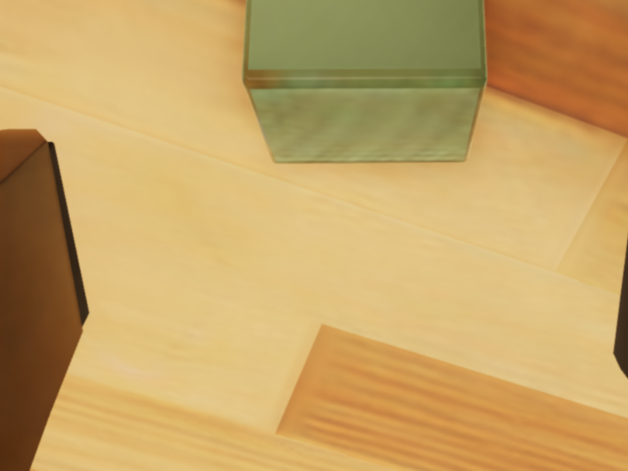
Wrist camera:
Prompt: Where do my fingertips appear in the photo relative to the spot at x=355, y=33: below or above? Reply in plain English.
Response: The fingertips appear below the spot at x=355, y=33 in the photo.

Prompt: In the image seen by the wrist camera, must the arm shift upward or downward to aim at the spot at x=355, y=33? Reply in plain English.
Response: Head up to aim at the spot at x=355, y=33.

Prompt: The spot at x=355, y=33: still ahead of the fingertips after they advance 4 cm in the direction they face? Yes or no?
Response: no

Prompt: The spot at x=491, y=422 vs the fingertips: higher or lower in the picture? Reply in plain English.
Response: The spot at x=491, y=422 is lower in the picture.

